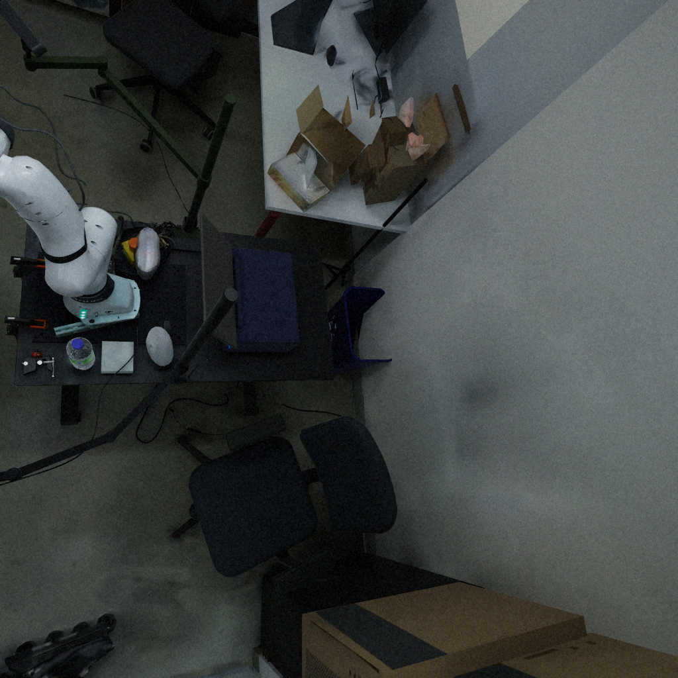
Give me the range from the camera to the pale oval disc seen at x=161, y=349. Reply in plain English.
I'd say 149 centimetres.
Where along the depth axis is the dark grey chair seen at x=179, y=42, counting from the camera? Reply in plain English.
243 centimetres from the camera.
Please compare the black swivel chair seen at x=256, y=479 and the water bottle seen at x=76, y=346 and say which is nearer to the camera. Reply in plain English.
The water bottle is nearer the lens.
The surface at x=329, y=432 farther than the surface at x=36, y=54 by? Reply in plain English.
Depth difference is 55 centimetres.
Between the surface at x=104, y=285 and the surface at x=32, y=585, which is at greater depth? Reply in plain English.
The surface at x=32, y=585, by depth.
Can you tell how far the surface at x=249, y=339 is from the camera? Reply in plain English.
It's about 161 centimetres away.
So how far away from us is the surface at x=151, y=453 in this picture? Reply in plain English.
Roughly 225 centimetres.
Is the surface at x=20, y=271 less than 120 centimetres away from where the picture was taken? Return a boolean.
False
